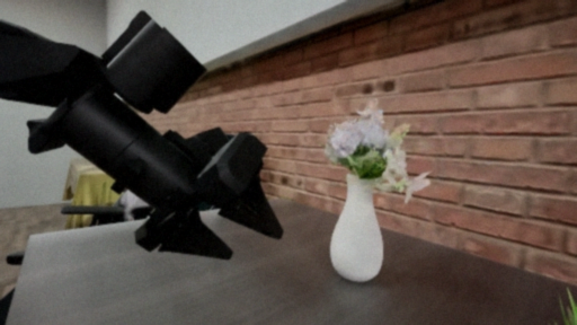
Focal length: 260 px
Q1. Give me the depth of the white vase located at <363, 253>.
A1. The white vase located at <363, 253> is at a depth of 48.3 centimeters.

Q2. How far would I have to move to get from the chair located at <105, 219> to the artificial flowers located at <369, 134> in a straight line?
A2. The segment joining the chair located at <105, 219> and the artificial flowers located at <369, 134> has a length of 138.0 centimeters.

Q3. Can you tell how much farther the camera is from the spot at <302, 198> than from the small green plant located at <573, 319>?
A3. The depth of the spot at <302, 198> exceeds that of the small green plant located at <573, 319> by 80.3 centimeters.

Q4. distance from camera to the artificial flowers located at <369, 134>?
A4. In camera coordinates, the artificial flowers located at <369, 134> has a depth of 41.4 centimeters.

